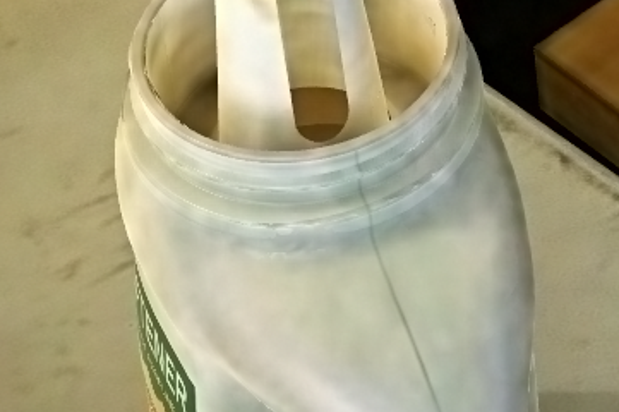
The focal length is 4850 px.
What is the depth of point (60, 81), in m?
1.240
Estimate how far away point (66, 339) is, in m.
1.175
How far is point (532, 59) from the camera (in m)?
2.560
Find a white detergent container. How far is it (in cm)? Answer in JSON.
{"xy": [369, 126], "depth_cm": 98.8}
